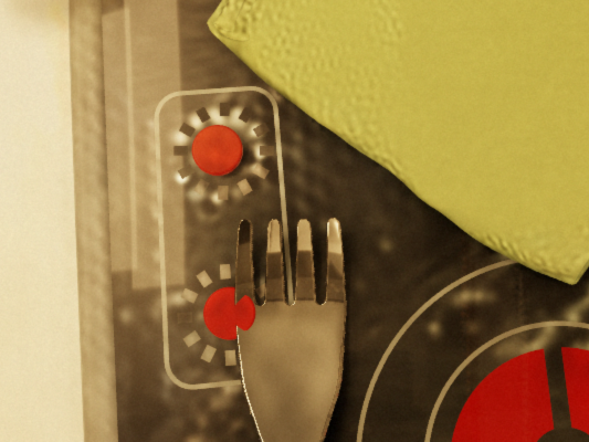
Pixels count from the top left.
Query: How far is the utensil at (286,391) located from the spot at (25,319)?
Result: 6 cm
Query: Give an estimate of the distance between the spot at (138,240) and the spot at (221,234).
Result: 2 cm
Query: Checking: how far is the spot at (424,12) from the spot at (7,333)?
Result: 12 cm
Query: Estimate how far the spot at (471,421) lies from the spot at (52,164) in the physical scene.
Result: 11 cm
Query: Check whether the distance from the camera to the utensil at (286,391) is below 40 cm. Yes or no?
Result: yes
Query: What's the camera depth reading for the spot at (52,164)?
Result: 20 cm
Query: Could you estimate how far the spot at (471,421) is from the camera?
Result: 18 cm
